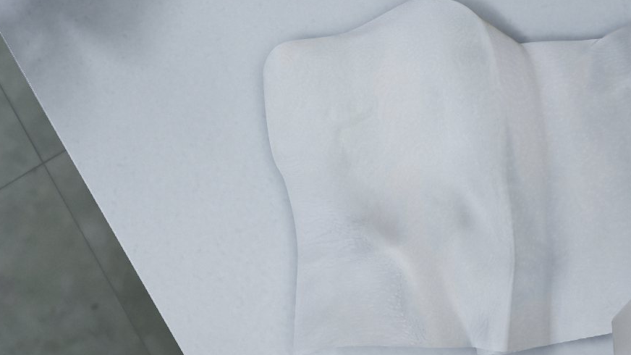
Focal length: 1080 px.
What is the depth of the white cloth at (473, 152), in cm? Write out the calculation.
Actual span ~ 25.2 cm
Opposite edges: (456, 0), (496, 354)
Apparent span = sqrt((496 - 456)**2 + (354 - 0)**2) = 356 px
Depth = focal length * actual span / apparent span = 1080 * 25.2 / 356 = 76.4 cm
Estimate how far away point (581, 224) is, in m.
0.735
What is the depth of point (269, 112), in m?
0.784
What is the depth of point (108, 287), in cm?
165.7
